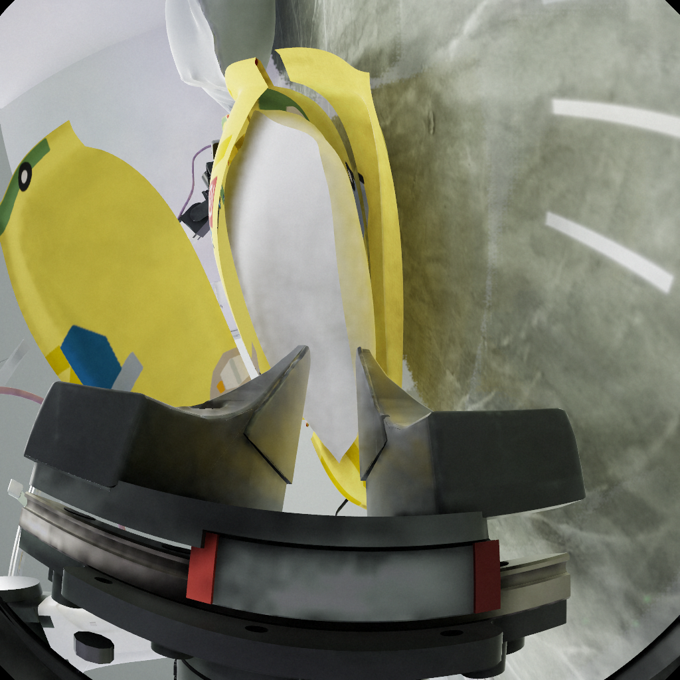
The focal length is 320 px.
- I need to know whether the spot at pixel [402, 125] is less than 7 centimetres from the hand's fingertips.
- No.
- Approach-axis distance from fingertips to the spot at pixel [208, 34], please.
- About 23.1 centimetres.
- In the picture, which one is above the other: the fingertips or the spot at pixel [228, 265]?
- The spot at pixel [228, 265].
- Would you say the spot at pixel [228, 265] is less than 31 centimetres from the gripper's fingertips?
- Yes.
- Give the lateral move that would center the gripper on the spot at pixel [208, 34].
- Left by 12.1 centimetres.
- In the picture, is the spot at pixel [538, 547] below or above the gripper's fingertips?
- Below.
